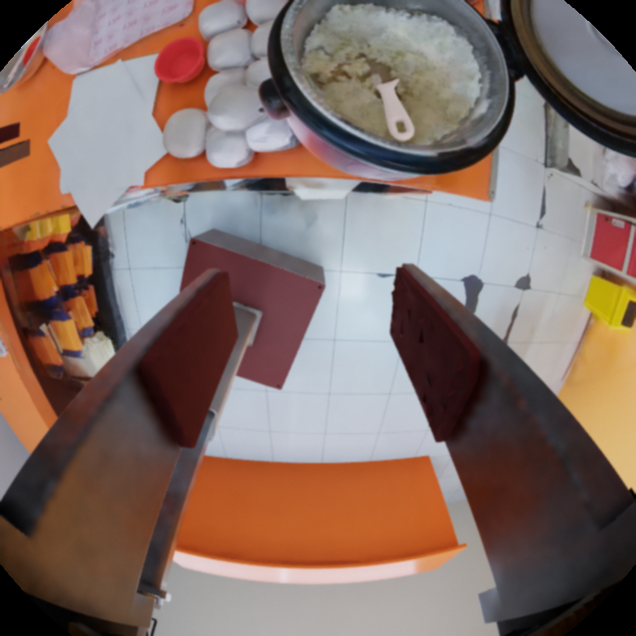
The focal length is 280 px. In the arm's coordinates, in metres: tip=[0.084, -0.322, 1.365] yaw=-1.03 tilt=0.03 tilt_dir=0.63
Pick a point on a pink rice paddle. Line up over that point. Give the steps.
Pink rice paddle: pixel (397, 114)
Going straight down, the gripper lands at: (314, 199)
Gap right in the picture: about 0.081 m
Gap up in the picture: about 0.112 m
Picture right, in the arm's axes = (cos(yaw), sin(yaw)) = (cos(-1.03), sin(-1.03)) = (0.515, -0.857)
Picture up, in the arm's axes = (-sin(yaw), cos(yaw)) = (0.857, 0.515)
Move = gap right * picture right + gap up * picture up = 0.081 * (0.515, -0.857) + 0.112 * (0.857, 0.515) = (0.138, -0.012) m
Target = tip + move = (0.084, -0.322) + (0.138, -0.012) = (0.222, -0.334) m
Distance to move = sqrt(0.138^2 + (-0.012)^2) = 0.139 m
Already lined up (within 0.02 m)? 0.139 >= 0.02, so no
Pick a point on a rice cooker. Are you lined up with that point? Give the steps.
Rice cooker: pixel (372, 159)
Going straight down, the gripper lands at: (314, 199)
Gap right in the picture: about 0.055 m
Gap up in the picture: about 0.063 m
Picture right, in the arm's axes = (cos(yaw), sin(yaw)) = (cos(-1.03), sin(-1.03)) = (0.515, -0.857)
Picture up, in the arm's axes = (-sin(yaw), cos(yaw)) = (0.857, 0.515)
Move = gap right * picture right + gap up * picture up = 0.055 * (0.515, -0.857) + 0.063 * (0.857, 0.515) = (0.082, -0.015) m
Target = tip + move = (0.084, -0.322) + (0.082, -0.015) = (0.166, -0.337) m
Distance to move = sqrt(0.082^2 + (-0.015)^2) = 0.083 m
Lined up (within 0.02 m)? 0.083 >= 0.02, so no
